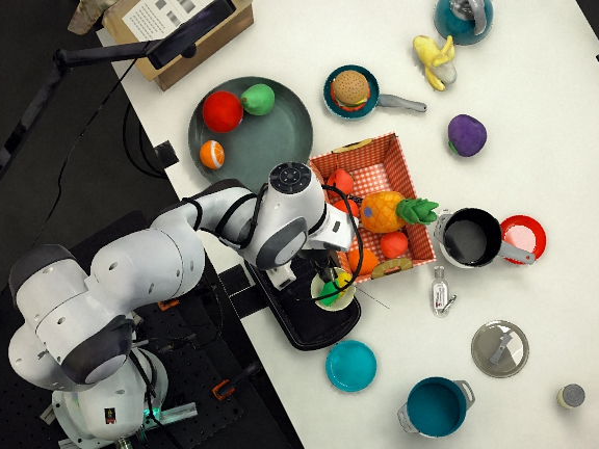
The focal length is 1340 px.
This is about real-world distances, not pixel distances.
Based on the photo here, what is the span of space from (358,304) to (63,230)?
1.120 meters

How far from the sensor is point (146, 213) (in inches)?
135.74

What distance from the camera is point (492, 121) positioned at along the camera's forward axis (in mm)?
2696

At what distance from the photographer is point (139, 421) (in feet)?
7.333

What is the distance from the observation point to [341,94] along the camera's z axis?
2.646m

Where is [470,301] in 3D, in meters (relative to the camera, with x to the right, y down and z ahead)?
(0.336, 0.152, 2.620)

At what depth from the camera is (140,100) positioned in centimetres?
271.2

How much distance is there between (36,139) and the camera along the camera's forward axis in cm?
349.1

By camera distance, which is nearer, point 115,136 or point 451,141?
point 451,141

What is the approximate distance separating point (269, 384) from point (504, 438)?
91.8cm

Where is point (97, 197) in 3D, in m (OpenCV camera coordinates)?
(-0.521, -0.068, 3.458)

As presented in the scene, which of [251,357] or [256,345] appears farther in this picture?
[251,357]

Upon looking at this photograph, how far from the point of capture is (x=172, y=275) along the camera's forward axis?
77.43 inches

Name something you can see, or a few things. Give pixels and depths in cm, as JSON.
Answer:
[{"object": "black pot", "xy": [459, 234], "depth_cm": 264.1}, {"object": "yellow banana plush", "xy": [427, 52], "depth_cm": 267.4}, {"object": "teal plate", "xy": [342, 361], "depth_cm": 259.6}, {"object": "hamburger toy", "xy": [353, 86], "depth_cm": 264.1}, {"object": "food can", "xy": [575, 397], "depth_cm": 251.9}, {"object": "teal frying pan", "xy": [402, 103], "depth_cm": 267.9}]

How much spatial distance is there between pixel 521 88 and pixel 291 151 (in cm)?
48.5

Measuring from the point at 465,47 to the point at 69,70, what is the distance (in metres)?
0.822

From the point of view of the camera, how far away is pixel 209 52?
270.4 cm
